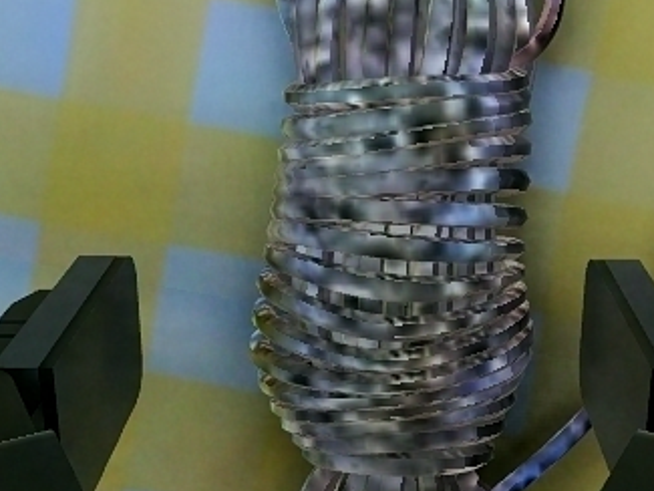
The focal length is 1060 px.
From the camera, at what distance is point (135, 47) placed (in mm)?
222

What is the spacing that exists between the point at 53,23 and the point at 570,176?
112 mm

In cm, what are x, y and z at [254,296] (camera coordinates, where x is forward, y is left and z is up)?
(22.9, 1.5, -1.1)

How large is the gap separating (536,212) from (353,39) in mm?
58

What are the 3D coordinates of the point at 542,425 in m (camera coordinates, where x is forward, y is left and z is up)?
(0.230, -0.047, -0.039)

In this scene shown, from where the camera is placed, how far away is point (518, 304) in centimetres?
19.7

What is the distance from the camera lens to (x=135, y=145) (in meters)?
0.225

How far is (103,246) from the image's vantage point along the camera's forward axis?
9.03 inches

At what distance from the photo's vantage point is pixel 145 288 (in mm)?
230

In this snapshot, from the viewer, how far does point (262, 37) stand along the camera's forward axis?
21.9 cm

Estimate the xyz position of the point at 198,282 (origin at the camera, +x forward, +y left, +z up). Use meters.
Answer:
(0.229, 0.027, -0.008)

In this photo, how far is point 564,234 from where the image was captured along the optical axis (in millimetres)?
222

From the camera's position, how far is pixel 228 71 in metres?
0.221

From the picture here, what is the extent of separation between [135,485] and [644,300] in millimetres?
142

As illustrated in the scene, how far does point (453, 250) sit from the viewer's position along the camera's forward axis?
7.37 inches
